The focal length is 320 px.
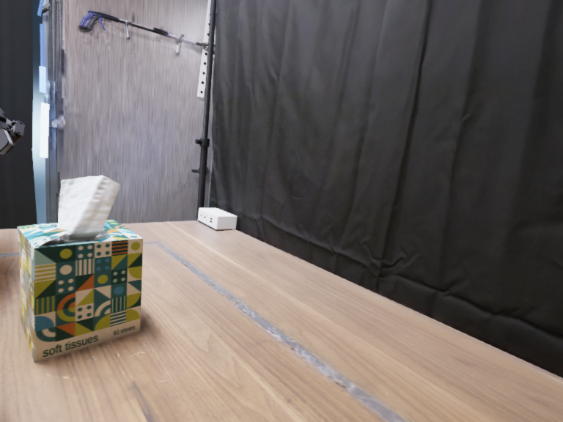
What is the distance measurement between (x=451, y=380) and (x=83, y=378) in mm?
417

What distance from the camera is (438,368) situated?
40.6cm

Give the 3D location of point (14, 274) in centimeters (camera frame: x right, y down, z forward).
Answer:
(-45.9, 10.9, 54.1)

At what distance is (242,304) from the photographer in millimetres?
521

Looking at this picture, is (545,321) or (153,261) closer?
(545,321)

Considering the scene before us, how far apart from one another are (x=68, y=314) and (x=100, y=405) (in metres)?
0.11

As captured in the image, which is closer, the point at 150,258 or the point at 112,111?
the point at 150,258

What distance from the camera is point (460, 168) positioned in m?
0.50

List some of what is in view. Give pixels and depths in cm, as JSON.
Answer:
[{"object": "tissue box", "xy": [104, 286], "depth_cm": 37.4}, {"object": "white tissue", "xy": [83, 211], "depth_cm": 36.2}, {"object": "white power socket box", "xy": [215, 217], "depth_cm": 98.1}]

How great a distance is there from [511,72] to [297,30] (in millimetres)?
513

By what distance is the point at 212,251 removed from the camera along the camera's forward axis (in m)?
0.78

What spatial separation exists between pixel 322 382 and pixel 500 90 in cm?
47.0

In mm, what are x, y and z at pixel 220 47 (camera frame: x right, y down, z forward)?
(-210, -561, 1080)

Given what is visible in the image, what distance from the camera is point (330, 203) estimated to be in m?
0.73

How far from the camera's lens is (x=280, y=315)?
49.8cm

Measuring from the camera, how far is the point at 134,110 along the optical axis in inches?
77.44

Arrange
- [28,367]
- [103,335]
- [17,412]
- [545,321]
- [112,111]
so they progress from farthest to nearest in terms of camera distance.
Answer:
[112,111] > [545,321] > [103,335] > [28,367] > [17,412]

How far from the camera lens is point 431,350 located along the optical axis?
44.5cm
